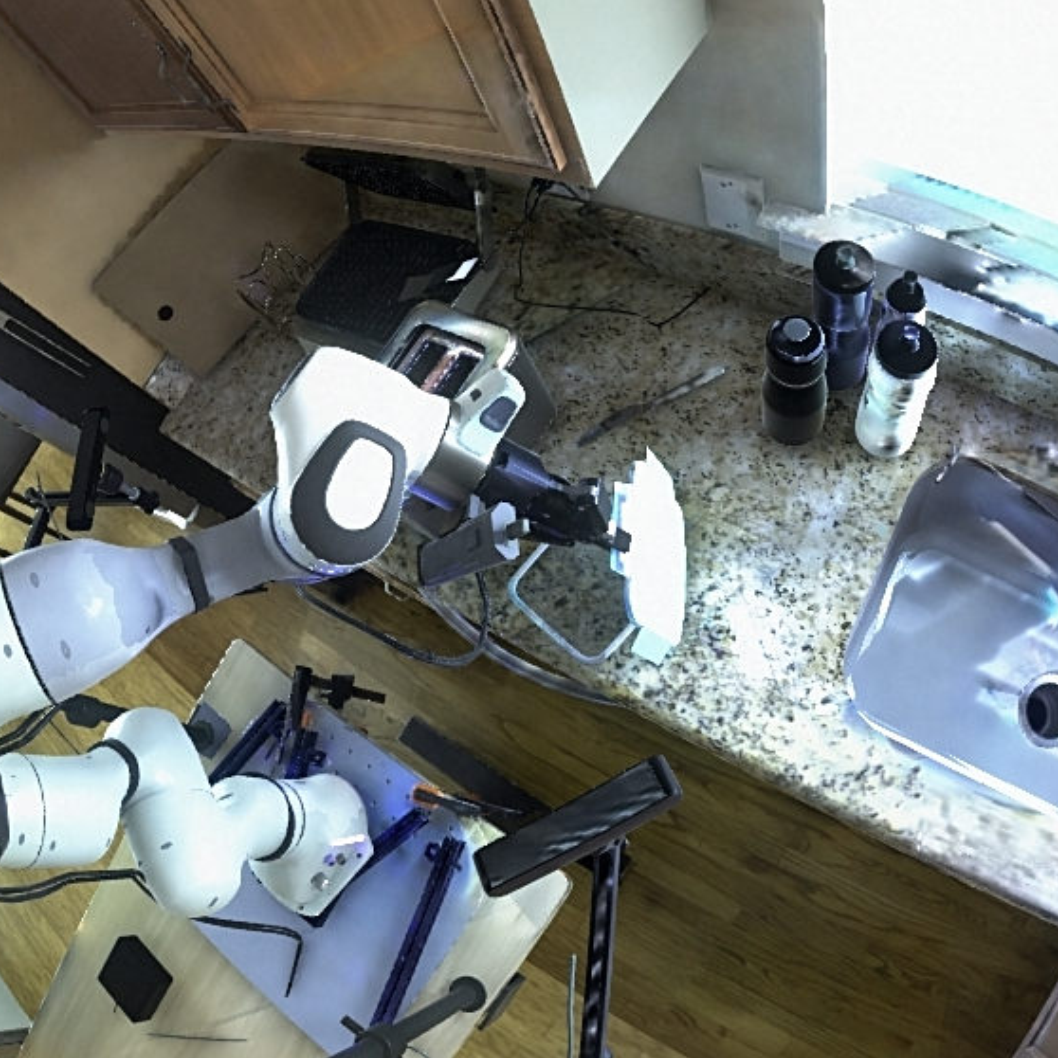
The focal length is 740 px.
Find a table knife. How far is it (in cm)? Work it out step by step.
Location: (636, 410)
Edges: (576, 440), (721, 366)
Size in pixels = sqrt((721 - 576)^2 + (440 - 366)^2) = 163 px
Physical size: about 23.5 cm
Distance from the camera = focal length * physical size / size in pixels = 740 * 23.5 / 163 = 106.7 cm
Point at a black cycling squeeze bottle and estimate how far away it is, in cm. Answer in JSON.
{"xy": [787, 418], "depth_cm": 86.6}
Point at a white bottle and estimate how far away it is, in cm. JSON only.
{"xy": [893, 435], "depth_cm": 82.8}
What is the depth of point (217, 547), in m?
0.594
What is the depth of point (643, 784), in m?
0.525
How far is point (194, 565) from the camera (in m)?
0.567
